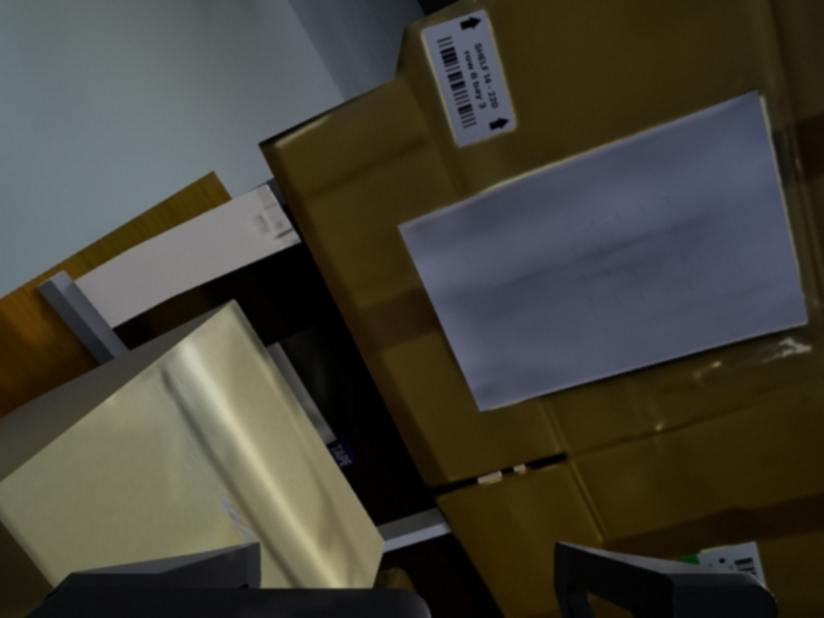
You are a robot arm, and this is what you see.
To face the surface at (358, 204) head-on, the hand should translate 4.0 cm left and 13.5 cm up.
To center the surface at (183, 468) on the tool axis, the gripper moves 13.3 cm left and 3.5 cm down.
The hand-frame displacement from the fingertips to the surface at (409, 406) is 0.6 cm right, 6.2 cm down and 43.4 cm forward.
